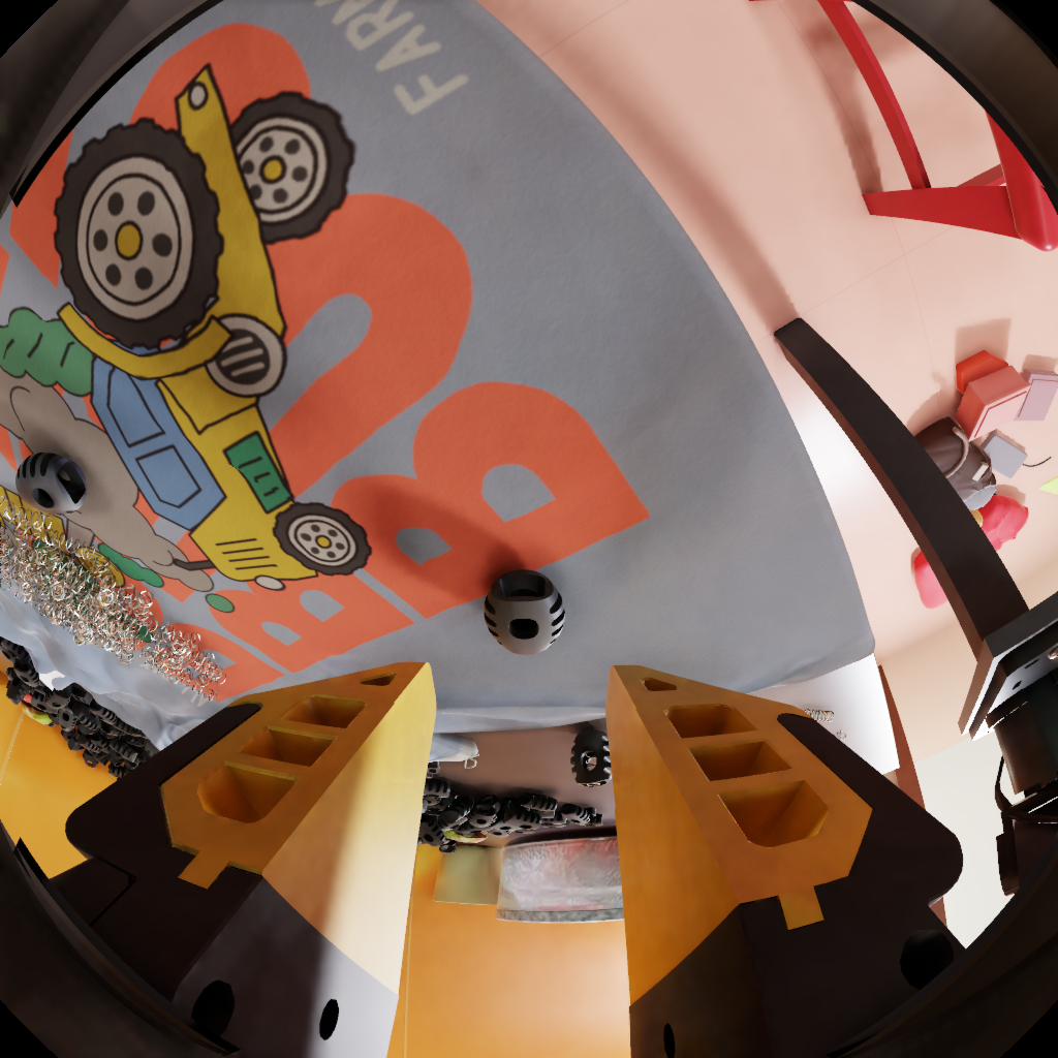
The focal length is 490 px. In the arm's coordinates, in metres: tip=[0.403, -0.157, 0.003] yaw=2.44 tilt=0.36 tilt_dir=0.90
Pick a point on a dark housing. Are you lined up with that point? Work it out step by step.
Dark housing: pixel (534, 632)
Where the gripper would land: (518, 640)
Error right in the image ~ 0.004 m
Error up in the image ~ 0.002 m
Image right, in the arm's axes = (cos(yaw), sin(yaw)) = (cos(2.44), sin(2.44)) = (-0.764, 0.645)
Image up, in the arm's axes = (-sin(yaw), cos(yaw)) = (-0.645, -0.764)
Move = error right * image right + error up * image up = 0.004 * (-0.764, 0.645) + 0.002 * (-0.645, -0.764) = (-0.004, 0.001) m
Goal = tip + move = (0.403, -0.157) + (-0.004, 0.001) = (0.399, -0.156) m
Length of the move = sqrt((-0.004)**2 + 0.001**2) = 0.004 m
Lined up (within 0.02 m)? 0.004 < 0.02, so yes
